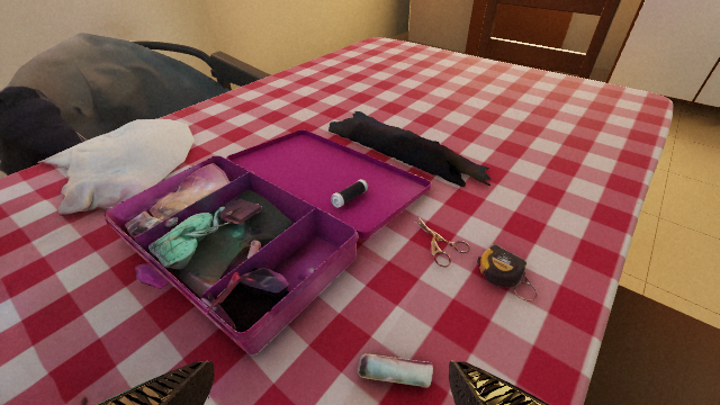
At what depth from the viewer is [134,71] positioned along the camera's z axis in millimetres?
1207

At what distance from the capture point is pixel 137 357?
347 mm

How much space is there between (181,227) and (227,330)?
0.154 meters

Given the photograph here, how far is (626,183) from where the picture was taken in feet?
1.789

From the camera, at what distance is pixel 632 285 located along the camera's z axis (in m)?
1.314

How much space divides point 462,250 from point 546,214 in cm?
14.7

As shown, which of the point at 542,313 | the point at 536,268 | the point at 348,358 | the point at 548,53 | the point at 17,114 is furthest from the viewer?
the point at 548,53

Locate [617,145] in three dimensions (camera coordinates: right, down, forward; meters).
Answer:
(0.462, -0.102, 0.631)

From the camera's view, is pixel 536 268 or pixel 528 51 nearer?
pixel 536 268

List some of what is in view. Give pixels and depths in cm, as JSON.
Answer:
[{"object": "white cloth", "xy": [92, 164], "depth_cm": 59.2}, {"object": "black fabric", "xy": [423, 147], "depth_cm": 60.1}, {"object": "purple sewing box", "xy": [293, 159], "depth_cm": 59.0}, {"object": "gold scissors", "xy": [423, 226], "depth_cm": 47.5}, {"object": "flat brownish-mauve slab", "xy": [241, 212], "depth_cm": 44.8}]

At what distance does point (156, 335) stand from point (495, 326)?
0.352 m

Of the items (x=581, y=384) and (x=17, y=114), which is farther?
(x=17, y=114)

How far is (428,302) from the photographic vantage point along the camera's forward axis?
389mm

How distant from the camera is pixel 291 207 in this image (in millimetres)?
479

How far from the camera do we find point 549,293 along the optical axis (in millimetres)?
396

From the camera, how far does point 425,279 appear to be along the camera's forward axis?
41.3cm

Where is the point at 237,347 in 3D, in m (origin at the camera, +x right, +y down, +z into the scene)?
(-0.123, 0.146, 0.353)

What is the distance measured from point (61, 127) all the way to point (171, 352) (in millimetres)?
811
